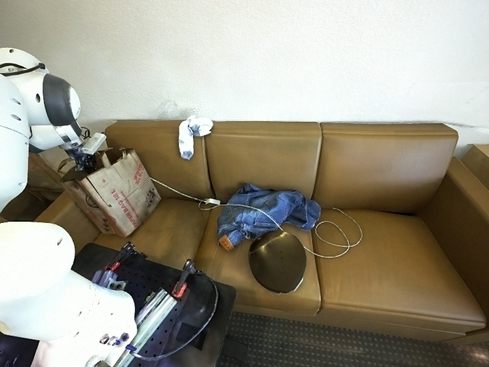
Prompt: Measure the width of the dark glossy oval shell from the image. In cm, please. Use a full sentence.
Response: Edge to edge, the dark glossy oval shell spans about 24.6 cm.

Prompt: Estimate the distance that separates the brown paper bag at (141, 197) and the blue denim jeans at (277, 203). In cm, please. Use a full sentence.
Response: In the real scene, the brown paper bag at (141, 197) and the blue denim jeans at (277, 203) are separated by 73.6 cm, point to point.

